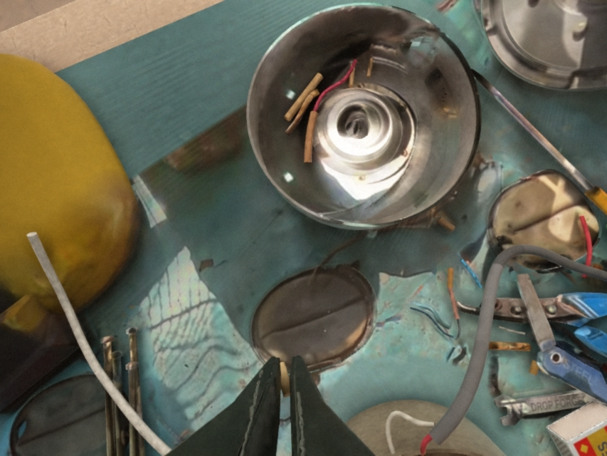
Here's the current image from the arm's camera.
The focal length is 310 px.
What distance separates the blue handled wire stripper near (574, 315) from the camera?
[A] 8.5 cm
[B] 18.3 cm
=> [B] 18.3 cm
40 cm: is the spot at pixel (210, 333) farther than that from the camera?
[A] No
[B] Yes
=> [A] No
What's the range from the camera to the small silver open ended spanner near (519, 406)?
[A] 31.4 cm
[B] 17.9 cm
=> [B] 17.9 cm
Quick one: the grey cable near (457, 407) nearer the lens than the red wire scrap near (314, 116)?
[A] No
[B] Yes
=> [B] Yes
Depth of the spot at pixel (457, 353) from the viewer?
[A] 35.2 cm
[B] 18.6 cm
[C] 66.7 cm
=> [B] 18.6 cm
